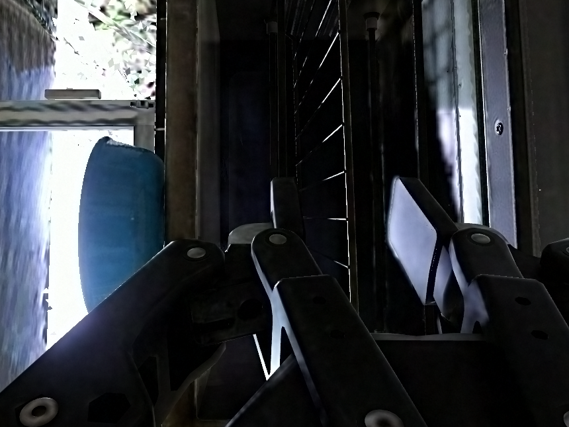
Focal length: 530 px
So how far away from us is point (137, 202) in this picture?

Close to 279 millimeters.

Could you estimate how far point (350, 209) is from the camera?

Somewhere near 300 millimeters.

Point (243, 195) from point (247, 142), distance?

It's about 59 millimeters.

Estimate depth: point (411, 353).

That's 93 millimeters.

